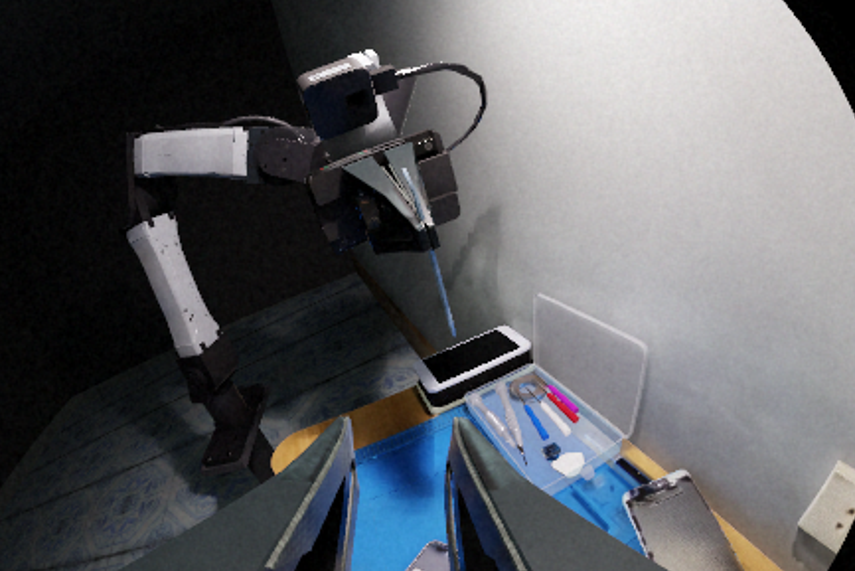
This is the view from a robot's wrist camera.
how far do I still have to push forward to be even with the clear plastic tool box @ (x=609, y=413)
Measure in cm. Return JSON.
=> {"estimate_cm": 17.1}
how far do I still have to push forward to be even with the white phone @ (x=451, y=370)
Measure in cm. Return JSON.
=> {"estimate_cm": 30.3}
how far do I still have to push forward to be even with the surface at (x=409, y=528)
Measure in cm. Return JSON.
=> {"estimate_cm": 11.2}
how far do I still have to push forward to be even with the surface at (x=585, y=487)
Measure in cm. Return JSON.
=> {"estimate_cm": 11.0}
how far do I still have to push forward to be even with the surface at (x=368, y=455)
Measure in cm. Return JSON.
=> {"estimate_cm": 22.5}
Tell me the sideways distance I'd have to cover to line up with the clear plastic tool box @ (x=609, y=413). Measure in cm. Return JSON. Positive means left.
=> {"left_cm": -21.0}
